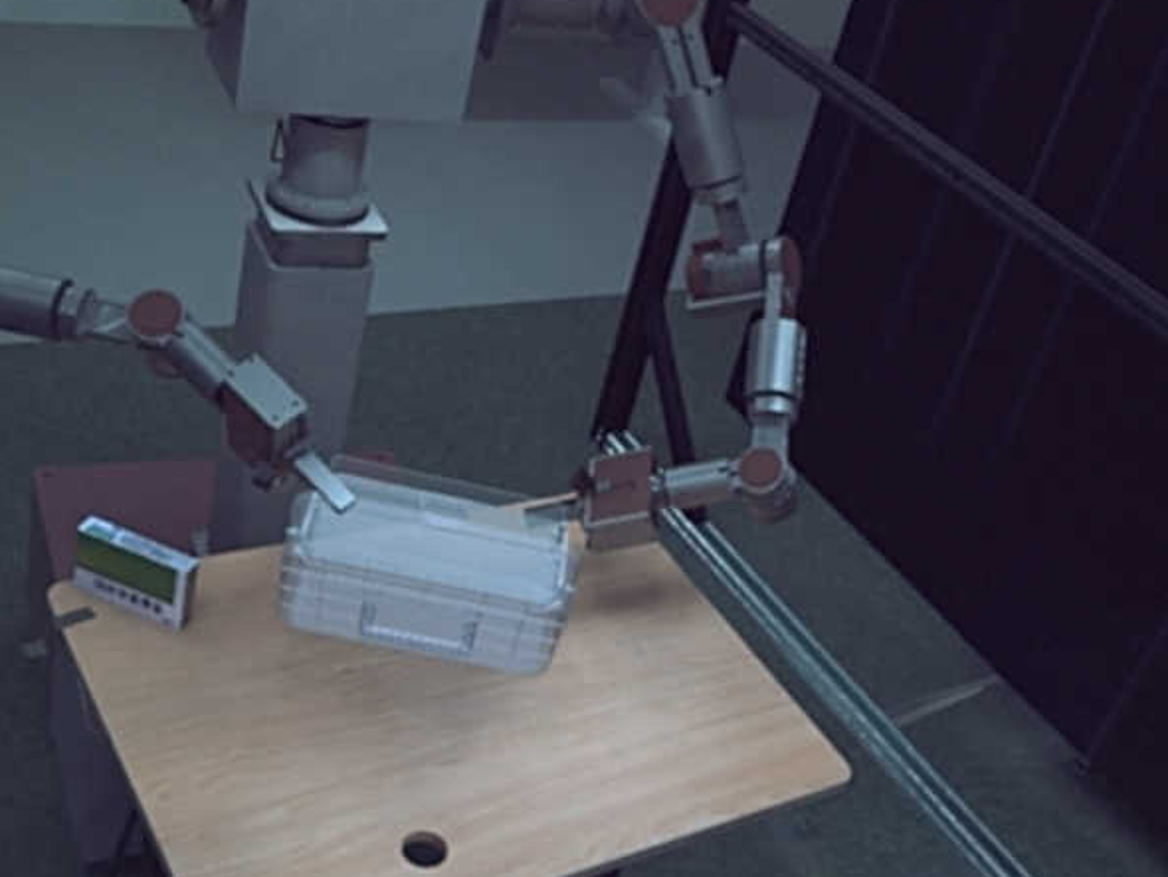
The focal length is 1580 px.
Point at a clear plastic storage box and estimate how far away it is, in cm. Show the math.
Position in the image: (389, 543)
Endpoints: (287, 536), (573, 593)
Span in the image = sqrt((573 - 287)^2 + (593 - 536)^2) = 292 px
True span ≈ 30.6 cm
Depth = focal length * true span / span in the image = 1580 * 30.6 / 292 = 165.6 cm
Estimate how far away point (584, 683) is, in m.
1.944
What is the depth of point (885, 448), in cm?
338.3
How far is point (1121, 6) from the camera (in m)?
2.744
